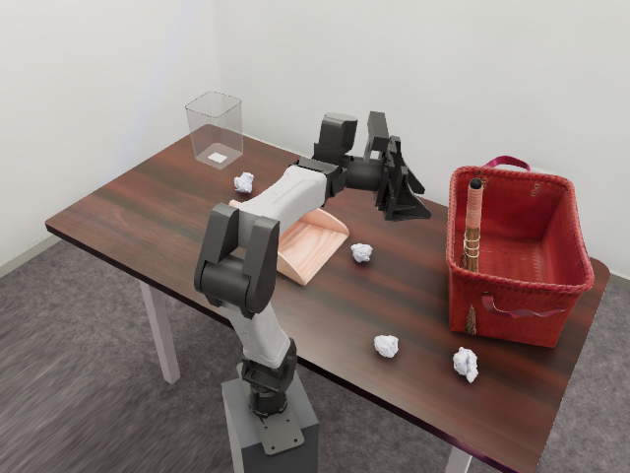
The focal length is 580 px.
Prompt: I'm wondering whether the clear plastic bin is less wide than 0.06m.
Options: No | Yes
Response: No

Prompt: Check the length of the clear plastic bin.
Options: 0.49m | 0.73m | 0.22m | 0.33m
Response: 0.22m

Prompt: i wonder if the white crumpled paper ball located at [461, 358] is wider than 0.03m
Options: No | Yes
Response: Yes

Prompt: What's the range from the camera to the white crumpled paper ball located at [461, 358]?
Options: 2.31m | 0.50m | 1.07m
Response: 1.07m

